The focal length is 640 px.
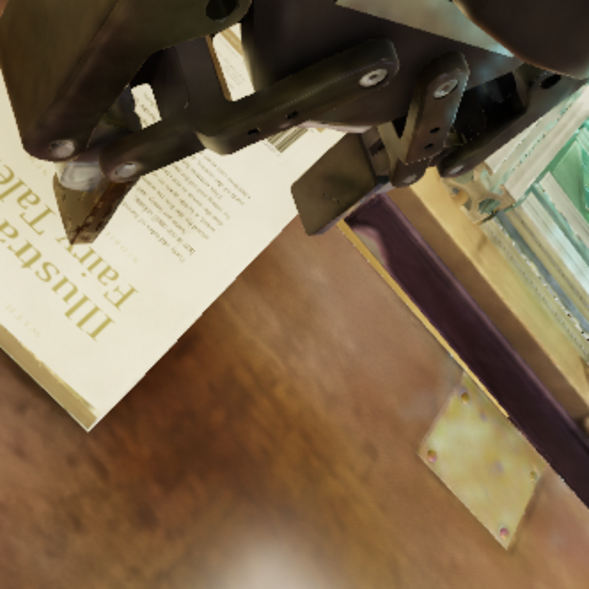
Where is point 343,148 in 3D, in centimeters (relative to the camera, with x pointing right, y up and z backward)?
(1.6, 4.8, -22.7)

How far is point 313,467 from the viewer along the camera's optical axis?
0.983 ft

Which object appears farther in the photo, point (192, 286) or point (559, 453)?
point (559, 453)

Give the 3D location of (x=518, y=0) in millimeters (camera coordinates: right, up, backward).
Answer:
(34, 45, -110)

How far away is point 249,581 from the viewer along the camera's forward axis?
0.26 meters

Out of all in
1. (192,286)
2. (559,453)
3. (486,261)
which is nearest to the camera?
(192,286)

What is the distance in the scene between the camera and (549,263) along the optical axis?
418 millimetres

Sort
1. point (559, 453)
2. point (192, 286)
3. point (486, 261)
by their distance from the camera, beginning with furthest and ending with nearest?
point (559, 453) → point (486, 261) → point (192, 286)

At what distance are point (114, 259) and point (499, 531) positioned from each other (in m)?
0.26

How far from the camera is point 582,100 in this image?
453 mm

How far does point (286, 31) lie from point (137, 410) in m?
0.18

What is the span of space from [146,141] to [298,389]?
18.8cm

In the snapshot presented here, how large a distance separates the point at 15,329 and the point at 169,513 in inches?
3.85

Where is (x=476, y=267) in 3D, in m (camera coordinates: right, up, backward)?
(0.117, 0.016, -0.430)

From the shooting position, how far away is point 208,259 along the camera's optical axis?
0.894 ft

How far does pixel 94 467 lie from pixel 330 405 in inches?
4.87

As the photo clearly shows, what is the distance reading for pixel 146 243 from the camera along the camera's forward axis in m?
0.26

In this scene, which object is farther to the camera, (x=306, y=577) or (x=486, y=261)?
(x=486, y=261)

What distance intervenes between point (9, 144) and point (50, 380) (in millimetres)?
94

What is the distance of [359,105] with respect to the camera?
167 millimetres

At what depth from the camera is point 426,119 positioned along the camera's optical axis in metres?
0.17

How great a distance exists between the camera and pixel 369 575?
296mm
